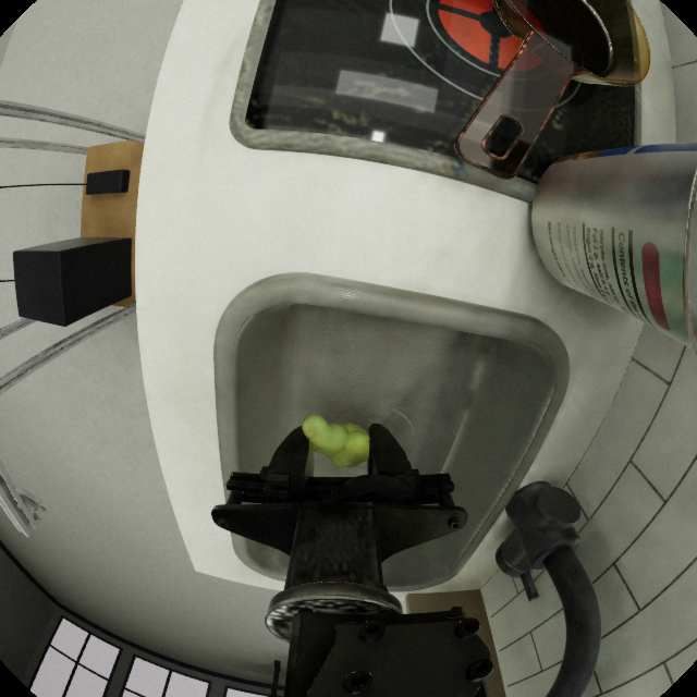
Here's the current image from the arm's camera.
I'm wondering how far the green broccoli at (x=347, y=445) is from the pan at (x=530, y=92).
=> ~0.167 meters
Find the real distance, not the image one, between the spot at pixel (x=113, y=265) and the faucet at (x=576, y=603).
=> ~0.926 meters
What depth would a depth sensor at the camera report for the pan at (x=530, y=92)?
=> ~0.074 meters
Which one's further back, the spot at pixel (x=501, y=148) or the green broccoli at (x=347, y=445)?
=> The green broccoli at (x=347, y=445)
